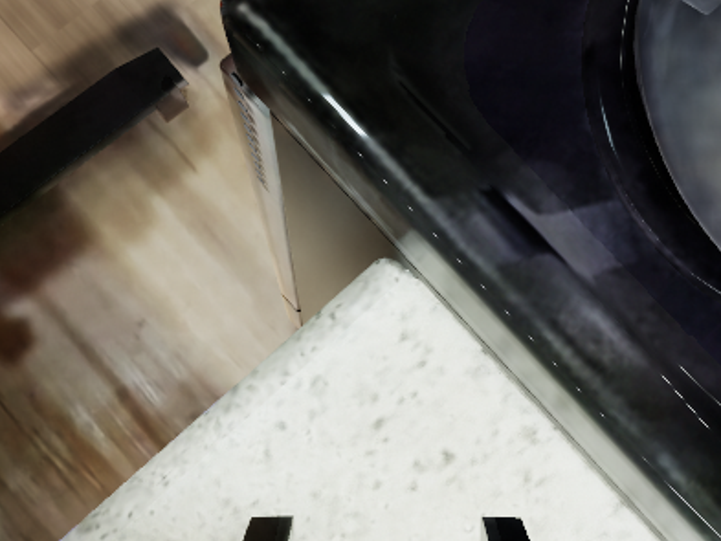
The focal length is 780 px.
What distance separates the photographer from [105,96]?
1125mm

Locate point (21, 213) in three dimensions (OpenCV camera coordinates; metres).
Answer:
(-0.495, -0.082, 1.159)

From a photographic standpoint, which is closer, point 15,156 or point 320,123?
point 320,123

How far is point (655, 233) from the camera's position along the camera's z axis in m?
0.251

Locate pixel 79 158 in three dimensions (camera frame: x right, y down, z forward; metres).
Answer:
(-0.393, -0.156, 1.113)

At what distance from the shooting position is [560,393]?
246mm

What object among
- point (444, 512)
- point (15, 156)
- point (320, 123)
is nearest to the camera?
point (320, 123)

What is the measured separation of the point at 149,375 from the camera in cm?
112.6

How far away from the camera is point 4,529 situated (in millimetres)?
1077

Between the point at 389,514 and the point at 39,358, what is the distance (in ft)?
3.166

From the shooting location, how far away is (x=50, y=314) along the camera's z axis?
1134 millimetres

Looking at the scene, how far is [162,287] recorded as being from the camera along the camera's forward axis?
3.775 feet

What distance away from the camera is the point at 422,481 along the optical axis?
0.923 ft

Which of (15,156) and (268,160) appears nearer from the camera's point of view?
(268,160)

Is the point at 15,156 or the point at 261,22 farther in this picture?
the point at 15,156

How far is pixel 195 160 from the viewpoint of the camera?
3.900ft

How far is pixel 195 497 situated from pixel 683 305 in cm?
17.9

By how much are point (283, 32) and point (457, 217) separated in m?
0.080

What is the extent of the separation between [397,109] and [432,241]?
1.70 inches

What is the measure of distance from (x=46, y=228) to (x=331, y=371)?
983 mm

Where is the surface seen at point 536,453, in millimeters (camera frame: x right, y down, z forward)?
(65, 68, 285)

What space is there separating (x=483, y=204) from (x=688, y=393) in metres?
0.087

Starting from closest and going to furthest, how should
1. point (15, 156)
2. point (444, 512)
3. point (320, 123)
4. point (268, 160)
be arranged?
point (320, 123), point (444, 512), point (268, 160), point (15, 156)
